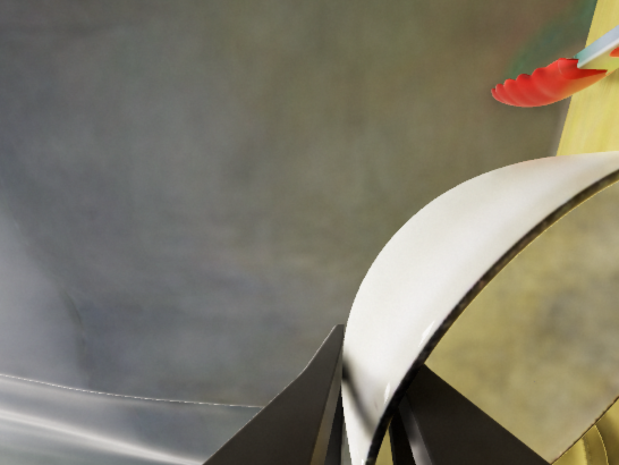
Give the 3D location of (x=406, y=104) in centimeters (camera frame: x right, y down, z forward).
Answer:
(7.8, -9.6, 23.6)

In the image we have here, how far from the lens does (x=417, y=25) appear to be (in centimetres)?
21.7

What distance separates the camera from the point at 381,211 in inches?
10.50

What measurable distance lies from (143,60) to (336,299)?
0.252 meters

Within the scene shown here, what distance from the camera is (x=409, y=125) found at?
241mm

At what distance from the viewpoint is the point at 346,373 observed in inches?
2.97

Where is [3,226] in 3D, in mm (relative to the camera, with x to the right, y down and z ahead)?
(-281, -2, 343)

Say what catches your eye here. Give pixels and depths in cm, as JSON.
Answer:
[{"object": "white bowl", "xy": [608, 281], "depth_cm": 10.7}]

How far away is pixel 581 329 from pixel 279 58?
0.797 ft

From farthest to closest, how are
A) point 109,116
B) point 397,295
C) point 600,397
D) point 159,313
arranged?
point 159,313
point 109,116
point 600,397
point 397,295

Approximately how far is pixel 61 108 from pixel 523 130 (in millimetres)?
367

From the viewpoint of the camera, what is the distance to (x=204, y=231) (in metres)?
0.292

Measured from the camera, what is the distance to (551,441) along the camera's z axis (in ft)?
0.358

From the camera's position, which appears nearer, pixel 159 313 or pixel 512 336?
pixel 512 336

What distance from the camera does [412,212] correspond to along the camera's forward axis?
0.882 ft

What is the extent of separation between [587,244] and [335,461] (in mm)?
118

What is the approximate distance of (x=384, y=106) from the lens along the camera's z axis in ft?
0.775
